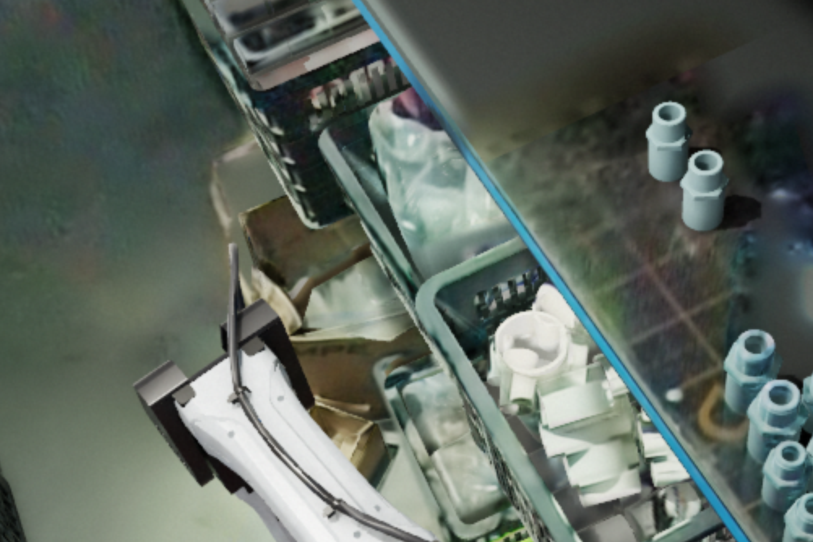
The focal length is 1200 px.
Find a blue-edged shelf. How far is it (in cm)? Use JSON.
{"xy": [393, 52], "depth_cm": 112.8}
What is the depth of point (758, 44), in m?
1.031
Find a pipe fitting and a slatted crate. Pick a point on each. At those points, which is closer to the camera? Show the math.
Pipe fitting: at (674, 130), depth ≈ 91.4 cm
Slatted crate: at (461, 320), depth ≈ 119.3 cm
Compare the depths: 91.4 < 119.3
Answer: pipe fitting
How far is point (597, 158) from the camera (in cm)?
98.2
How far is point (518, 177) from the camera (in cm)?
98.1
